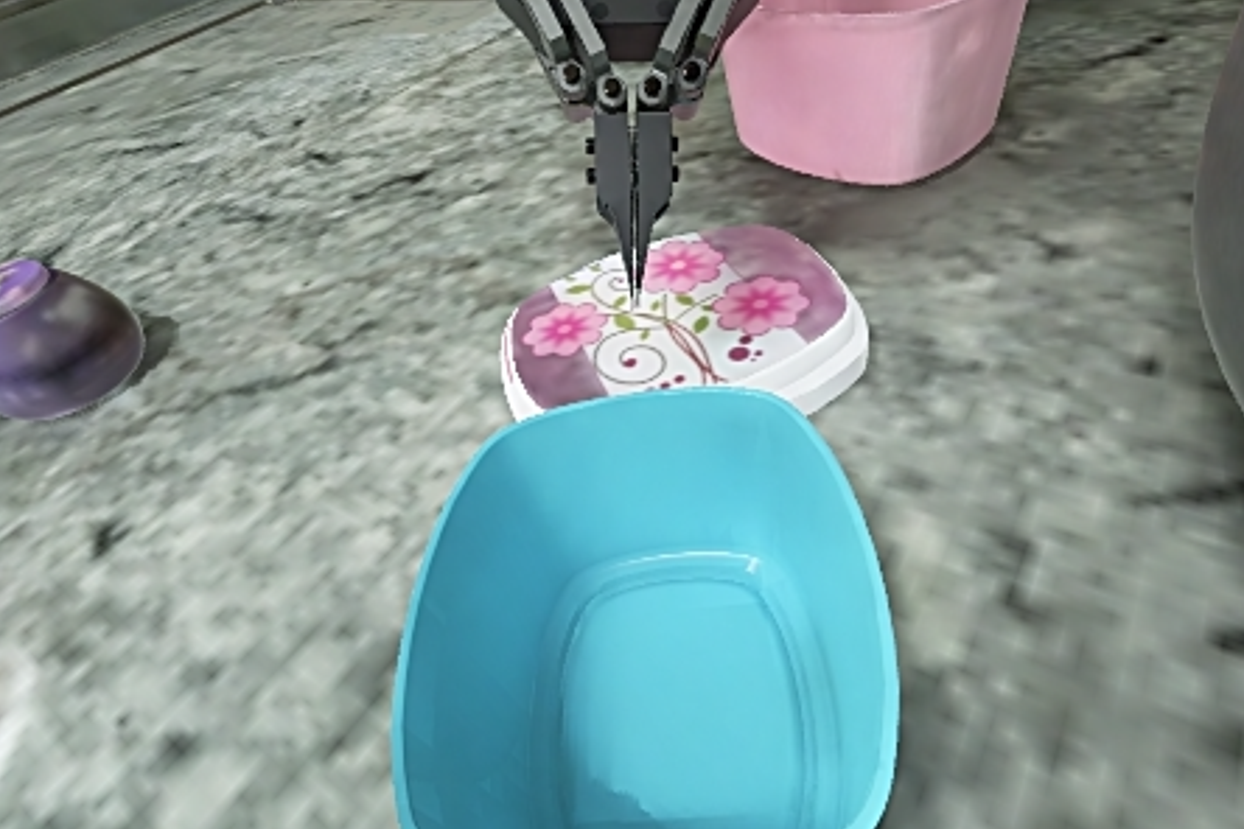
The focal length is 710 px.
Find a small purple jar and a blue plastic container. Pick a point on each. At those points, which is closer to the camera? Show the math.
Small purple jar: at (23, 379), depth ≈ 39.1 cm
Blue plastic container: at (715, 768), depth ≈ 20.7 cm
Depths: 20.7 < 39.1
Answer: blue plastic container
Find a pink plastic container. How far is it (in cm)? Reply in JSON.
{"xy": [869, 63], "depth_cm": 37.2}
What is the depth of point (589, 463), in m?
0.236
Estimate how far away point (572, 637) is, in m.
0.250
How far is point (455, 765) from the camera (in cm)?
17.4
